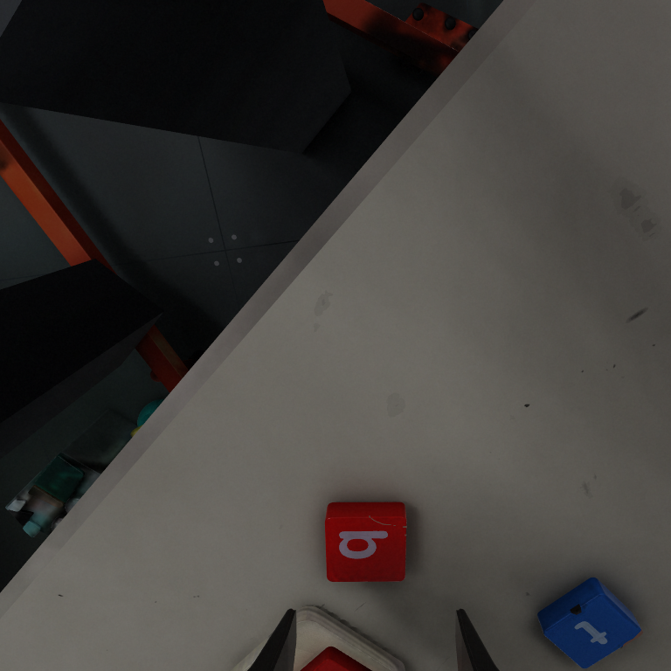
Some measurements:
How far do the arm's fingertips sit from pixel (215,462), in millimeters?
82 millimeters in a straight line.
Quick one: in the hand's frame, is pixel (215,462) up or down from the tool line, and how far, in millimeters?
You'd move 49 millimeters up.
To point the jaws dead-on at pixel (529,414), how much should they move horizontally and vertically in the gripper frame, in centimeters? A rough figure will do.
It's 6 centimeters right and 7 centimeters up.
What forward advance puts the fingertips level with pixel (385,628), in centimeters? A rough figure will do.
It's 5 centimeters.
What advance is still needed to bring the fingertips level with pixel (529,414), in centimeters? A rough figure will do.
Still 2 centimeters.
